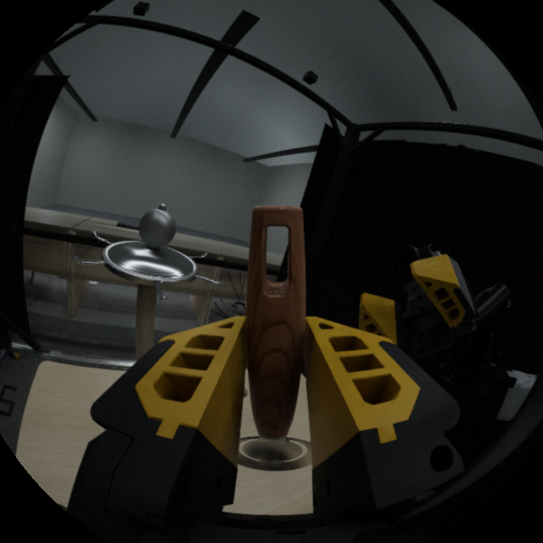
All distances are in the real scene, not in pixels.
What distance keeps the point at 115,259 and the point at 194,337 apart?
11.3cm

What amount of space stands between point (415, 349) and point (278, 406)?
0.543 ft

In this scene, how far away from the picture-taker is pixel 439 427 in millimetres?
26

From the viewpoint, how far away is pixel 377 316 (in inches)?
7.09

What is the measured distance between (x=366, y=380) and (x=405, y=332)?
197 millimetres

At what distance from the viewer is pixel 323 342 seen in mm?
65

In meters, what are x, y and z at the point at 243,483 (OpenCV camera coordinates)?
(-0.052, 0.403, 0.272)

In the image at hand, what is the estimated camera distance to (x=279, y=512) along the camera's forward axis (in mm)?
220

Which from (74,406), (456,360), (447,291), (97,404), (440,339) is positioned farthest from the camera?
(74,406)

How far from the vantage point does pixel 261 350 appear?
7.7cm

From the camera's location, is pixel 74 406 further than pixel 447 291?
Yes

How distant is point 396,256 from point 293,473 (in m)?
0.463

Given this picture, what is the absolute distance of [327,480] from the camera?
4.1cm

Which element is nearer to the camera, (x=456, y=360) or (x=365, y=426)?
(x=365, y=426)

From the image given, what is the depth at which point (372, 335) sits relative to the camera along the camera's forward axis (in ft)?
0.221

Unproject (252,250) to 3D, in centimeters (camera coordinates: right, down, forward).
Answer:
(-0.6, -0.7, 6.9)

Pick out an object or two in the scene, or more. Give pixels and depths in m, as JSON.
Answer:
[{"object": "silver metal stand", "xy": [168, 271], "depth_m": 0.148}, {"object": "wooden handled utensil", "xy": [271, 363], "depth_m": 0.078}]

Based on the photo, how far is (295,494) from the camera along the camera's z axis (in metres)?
0.265
